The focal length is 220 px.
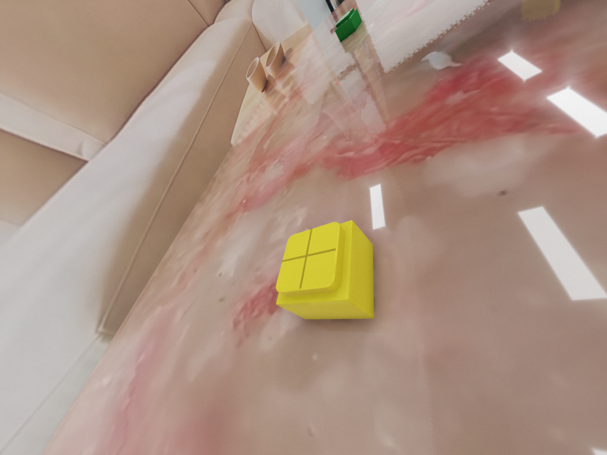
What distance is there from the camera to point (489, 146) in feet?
0.286

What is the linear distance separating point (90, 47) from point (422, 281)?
450 mm

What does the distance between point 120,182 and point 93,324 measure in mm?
174

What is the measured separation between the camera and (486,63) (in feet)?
0.380

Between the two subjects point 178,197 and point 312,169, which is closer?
point 312,169

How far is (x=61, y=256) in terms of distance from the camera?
0.228 m

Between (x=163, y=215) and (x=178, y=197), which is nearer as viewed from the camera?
(x=163, y=215)

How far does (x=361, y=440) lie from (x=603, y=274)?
0.241 ft

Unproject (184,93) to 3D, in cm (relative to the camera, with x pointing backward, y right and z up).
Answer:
(-38.9, -21.5, 24.1)

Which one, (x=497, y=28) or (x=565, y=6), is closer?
(x=565, y=6)

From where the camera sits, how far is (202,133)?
16.21 inches

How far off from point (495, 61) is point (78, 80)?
0.412 meters

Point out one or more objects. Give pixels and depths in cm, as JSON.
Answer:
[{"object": "yellow toy brick", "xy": [323, 267], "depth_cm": 7.3}]

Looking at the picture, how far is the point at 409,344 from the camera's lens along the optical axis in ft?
0.218

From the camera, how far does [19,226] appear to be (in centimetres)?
20.8

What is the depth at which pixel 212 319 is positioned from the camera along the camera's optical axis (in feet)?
0.461

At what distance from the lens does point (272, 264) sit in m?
0.133

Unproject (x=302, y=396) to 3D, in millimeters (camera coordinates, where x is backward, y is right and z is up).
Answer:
(-78, 0, -61)
